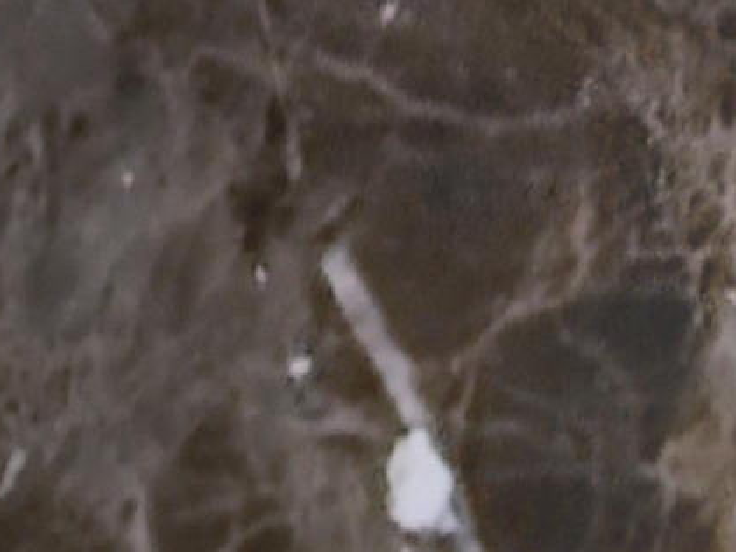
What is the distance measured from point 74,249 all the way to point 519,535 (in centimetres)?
5.0

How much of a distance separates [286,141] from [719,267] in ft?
0.143

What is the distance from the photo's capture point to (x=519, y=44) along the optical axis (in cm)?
17.5

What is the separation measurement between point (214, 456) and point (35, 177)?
32 mm

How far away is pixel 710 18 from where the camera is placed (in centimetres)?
17.5

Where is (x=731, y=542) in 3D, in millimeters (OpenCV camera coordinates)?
(35, 25, 168)

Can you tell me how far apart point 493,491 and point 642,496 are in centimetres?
1.4

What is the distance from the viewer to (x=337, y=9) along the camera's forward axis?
17.6cm

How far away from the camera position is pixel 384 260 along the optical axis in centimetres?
17.3

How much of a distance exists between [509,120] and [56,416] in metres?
0.052

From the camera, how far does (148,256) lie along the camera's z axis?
173 mm

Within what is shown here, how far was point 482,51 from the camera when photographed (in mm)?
175

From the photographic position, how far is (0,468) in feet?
0.561

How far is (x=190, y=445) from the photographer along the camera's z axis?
6.72 inches

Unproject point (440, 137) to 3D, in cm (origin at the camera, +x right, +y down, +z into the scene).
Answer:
(0.7, -1.3, 17.4)

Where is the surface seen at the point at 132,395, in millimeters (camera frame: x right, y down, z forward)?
(-22, 11, 172)

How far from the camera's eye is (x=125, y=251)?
17.3 cm
